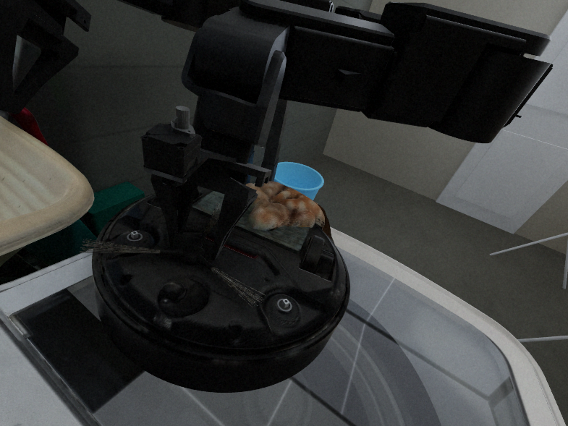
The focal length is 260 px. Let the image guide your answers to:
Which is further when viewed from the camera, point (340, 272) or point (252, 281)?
point (340, 272)

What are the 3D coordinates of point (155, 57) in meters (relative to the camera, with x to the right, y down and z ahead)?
(-0.503, -0.603, 0.977)

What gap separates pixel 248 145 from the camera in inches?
9.07

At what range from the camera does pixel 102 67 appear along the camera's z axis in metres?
0.838

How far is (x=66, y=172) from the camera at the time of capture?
0.383 m

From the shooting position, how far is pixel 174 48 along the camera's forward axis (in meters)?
1.027

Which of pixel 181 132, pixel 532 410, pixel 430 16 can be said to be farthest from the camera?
pixel 532 410

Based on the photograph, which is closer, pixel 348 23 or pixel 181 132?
pixel 181 132

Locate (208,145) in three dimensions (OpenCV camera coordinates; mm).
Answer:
(-65, -56, 212)

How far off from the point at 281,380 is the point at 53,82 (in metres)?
1.020

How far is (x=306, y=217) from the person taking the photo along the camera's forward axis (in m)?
0.365

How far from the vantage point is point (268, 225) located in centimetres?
32.9

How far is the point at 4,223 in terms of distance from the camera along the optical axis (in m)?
0.283

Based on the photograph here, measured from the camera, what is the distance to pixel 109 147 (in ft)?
3.197

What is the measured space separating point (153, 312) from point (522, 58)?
408mm

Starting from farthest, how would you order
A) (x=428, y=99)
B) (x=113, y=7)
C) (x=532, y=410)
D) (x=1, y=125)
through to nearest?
(x=113, y=7), (x=1, y=125), (x=532, y=410), (x=428, y=99)

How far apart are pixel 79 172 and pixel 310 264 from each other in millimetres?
388

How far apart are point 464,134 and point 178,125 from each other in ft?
1.028

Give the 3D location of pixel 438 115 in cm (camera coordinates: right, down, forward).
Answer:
(16.9, -10.7, 29.0)

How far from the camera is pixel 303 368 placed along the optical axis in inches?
10.16

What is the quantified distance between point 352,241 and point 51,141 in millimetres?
983

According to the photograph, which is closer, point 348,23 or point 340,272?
point 348,23

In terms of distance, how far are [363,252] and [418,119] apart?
27.2 centimetres
